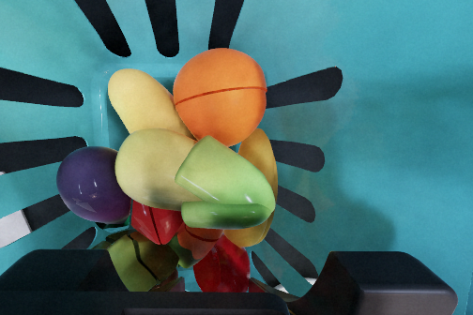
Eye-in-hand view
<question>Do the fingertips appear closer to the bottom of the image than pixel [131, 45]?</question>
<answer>Yes</answer>
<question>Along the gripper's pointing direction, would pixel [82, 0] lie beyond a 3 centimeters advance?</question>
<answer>Yes</answer>
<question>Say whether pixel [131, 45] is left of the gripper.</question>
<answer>Yes</answer>
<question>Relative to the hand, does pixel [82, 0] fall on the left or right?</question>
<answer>Left</answer>
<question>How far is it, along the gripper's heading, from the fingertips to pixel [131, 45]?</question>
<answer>~32 millimeters</answer>
